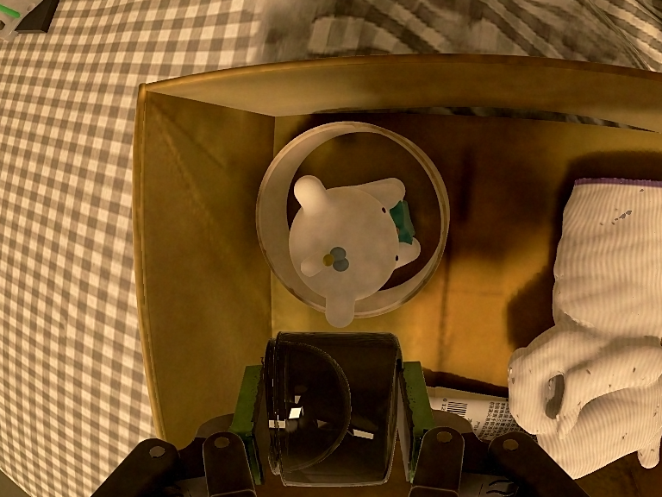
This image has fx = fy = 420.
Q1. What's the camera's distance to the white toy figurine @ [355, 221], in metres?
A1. 0.15

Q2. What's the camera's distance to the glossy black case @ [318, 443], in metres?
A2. 0.14

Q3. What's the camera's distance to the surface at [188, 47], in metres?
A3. 0.25

